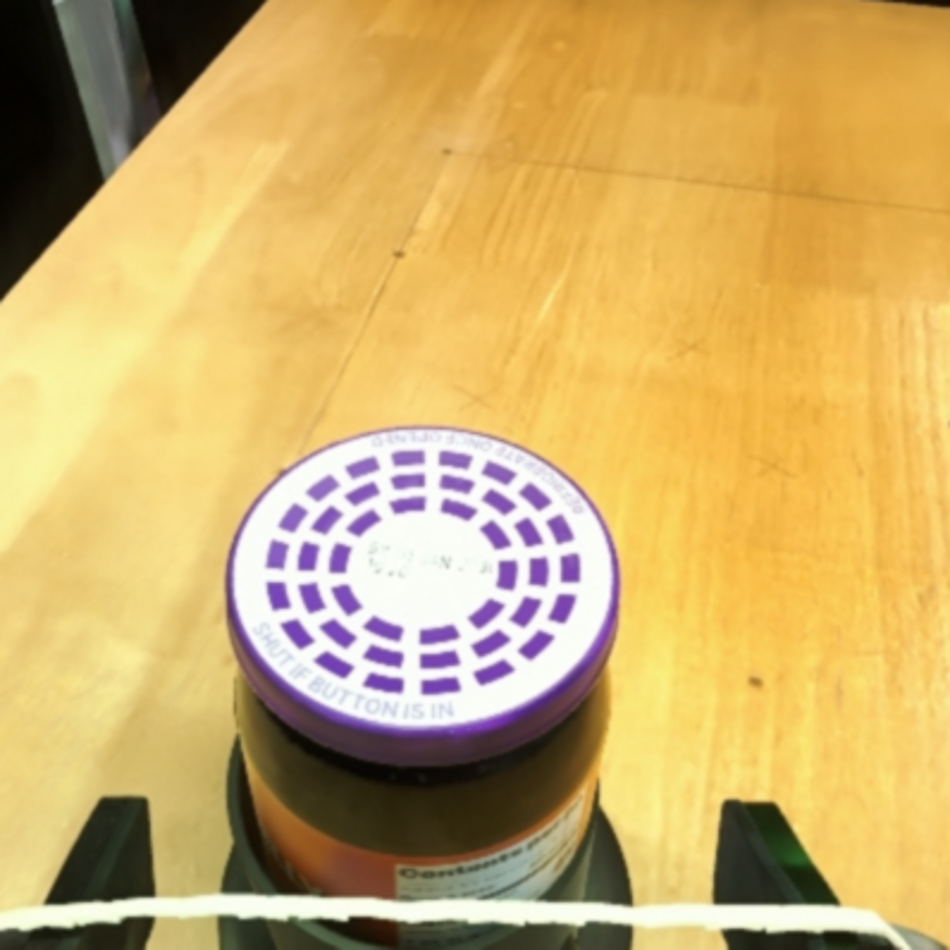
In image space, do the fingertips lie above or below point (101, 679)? Below.
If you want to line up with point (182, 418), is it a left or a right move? Left.
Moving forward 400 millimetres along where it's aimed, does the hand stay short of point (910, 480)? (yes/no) No.
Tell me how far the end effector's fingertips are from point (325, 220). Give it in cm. 36.1 centimetres.
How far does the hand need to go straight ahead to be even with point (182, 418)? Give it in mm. 240 millimetres.
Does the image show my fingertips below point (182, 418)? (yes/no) Yes.
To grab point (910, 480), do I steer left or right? Right.
